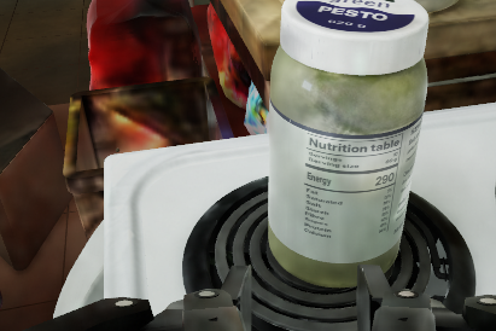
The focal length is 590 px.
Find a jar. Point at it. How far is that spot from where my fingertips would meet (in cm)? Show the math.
Where the fingertips would meet: pixel (304, 296), depth ≈ 18.5 cm
Jar: pixel (322, 163), depth ≈ 30.3 cm
Ahead = object depth - fingertip depth = 30.3 - 18.5 = 11.8 cm
Right of the fingertips ≈ 1.0 cm
Down from the fingertips ≈ -4.0 cm
Total distance = sqrt(ahead^2 + right^2 + down^2) = sqrt(11.8^2 + 1.0^2 + (-4.0)^2) = 12.5 cm
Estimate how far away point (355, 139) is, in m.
0.292
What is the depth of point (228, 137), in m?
0.735
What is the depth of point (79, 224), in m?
1.727
